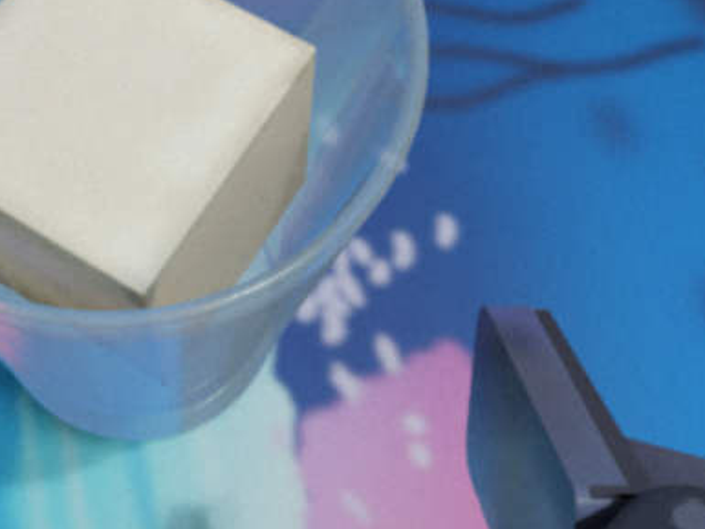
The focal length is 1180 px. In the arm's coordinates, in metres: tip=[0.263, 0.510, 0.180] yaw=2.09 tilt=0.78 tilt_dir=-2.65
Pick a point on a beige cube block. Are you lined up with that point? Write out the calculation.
Beige cube block: at (101, 48)
Spot straight below the gripper: (141, 494)
Offset right in the picture ≈ -0.005 m
Offset up in the picture ≈ 0.055 m
Picture right, in the arm's axes = (cos(yaw), sin(yaw)) = (cos(2.09), sin(2.09)) = (-0.496, 0.868)
Picture up, in the arm's axes = (-sin(yaw), cos(yaw)) = (-0.868, -0.496)
Move = offset right × picture right + offset up × picture up = -0.005 × (-0.496, 0.868) + 0.055 × (-0.868, -0.496) = (-0.045, -0.032) m
New position = tip + move = (0.263, 0.510) + (-0.045, -0.032) = (0.218, 0.478) m
Length of the move = √((-0.045)² + (-0.032)²) = 0.055 m
Lined up (within 0.02 m)? 0.055 ≥ 0.02, so no
